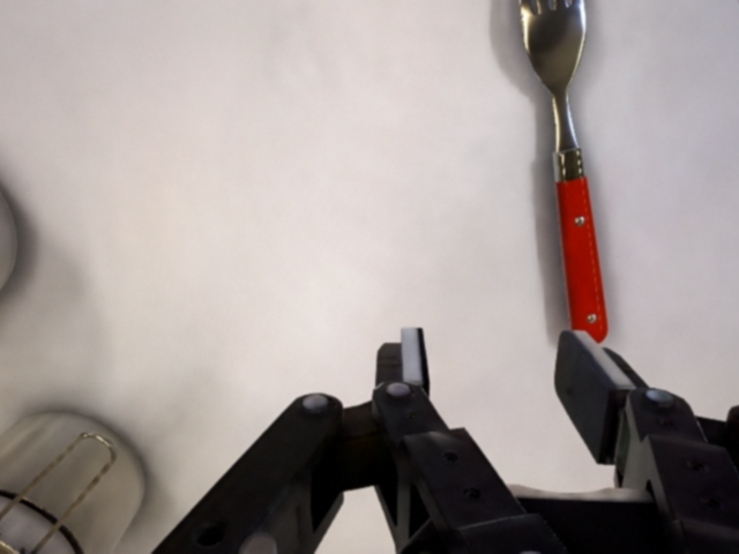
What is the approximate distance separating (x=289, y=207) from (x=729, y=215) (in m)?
0.21

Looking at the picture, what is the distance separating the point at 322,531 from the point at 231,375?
0.636ft

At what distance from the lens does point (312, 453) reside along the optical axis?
100mm

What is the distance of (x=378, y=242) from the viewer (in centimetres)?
26.7

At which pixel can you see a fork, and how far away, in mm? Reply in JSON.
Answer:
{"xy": [566, 34], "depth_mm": 226}

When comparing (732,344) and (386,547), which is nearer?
(732,344)

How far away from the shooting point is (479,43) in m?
0.24

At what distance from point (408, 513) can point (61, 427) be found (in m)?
0.26

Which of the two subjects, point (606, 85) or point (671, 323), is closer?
point (606, 85)

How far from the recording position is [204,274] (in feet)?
0.90

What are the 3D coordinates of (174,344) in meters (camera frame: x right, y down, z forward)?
(-0.107, 0.037, 0.287)

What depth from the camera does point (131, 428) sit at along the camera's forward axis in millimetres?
304

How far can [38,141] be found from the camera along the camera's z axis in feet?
0.84

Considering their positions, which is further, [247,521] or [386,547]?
[386,547]

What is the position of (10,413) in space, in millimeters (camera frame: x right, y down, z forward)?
(-209, 80, 303)

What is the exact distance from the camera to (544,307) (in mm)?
275

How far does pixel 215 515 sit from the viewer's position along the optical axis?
8.4 centimetres

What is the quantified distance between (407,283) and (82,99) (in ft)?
0.59
